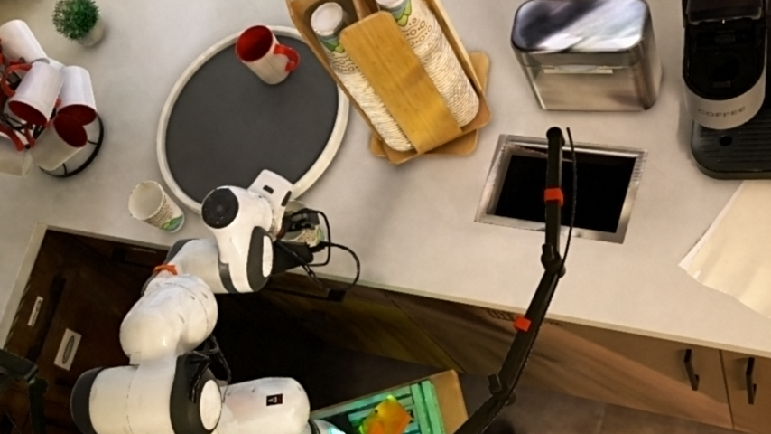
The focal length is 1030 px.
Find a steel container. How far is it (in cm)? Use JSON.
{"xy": [610, 67], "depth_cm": 178.8}
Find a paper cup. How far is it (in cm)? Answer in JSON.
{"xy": [170, 215], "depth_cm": 221.3}
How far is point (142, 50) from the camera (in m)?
2.476
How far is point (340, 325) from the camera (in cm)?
258.1
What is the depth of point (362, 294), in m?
2.190
